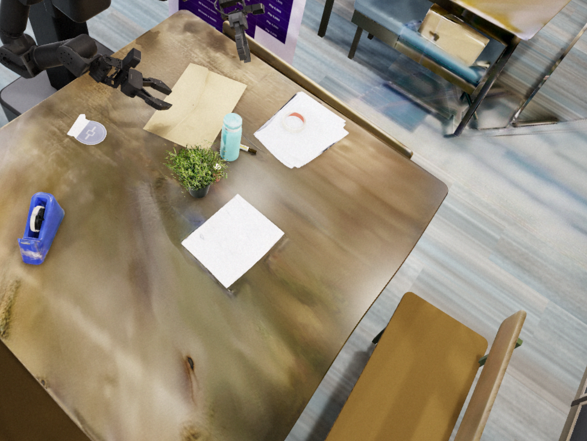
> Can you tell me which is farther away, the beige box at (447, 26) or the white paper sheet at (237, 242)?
beige box
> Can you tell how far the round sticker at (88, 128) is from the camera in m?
1.93
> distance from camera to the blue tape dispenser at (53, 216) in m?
1.68
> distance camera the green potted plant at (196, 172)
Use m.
1.72
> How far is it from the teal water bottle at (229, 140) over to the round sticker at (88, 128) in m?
0.53
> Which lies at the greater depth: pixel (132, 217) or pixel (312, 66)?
pixel (312, 66)
